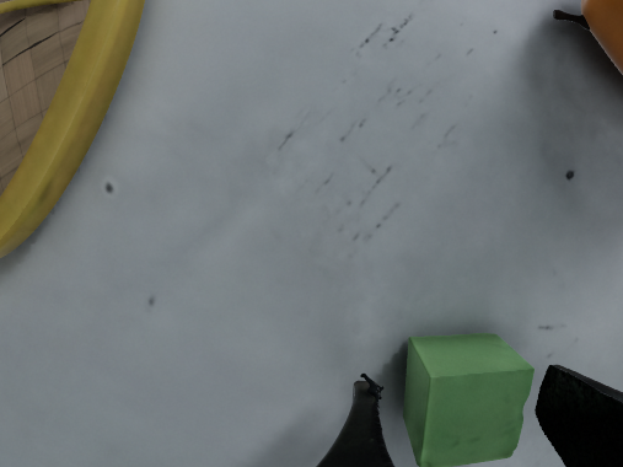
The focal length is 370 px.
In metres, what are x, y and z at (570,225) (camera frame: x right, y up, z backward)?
(0.101, 0.004, -0.120)

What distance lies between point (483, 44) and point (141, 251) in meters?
0.15

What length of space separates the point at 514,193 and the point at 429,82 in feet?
0.17

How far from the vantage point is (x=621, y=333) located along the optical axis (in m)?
0.12

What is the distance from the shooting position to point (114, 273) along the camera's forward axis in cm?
13.1

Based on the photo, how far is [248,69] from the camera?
123 millimetres

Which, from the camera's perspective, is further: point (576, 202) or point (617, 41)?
point (576, 202)

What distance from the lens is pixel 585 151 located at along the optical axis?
0.385ft

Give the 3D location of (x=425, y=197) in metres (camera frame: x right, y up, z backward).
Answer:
(0.039, 0.013, -0.123)

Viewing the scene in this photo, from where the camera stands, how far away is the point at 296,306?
128mm

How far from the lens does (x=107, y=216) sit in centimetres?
12.9

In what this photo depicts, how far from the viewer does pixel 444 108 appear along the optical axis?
0.12m

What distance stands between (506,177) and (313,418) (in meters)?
0.12

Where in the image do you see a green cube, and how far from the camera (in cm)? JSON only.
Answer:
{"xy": [479, 388], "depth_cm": 9.2}

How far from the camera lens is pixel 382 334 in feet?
0.42
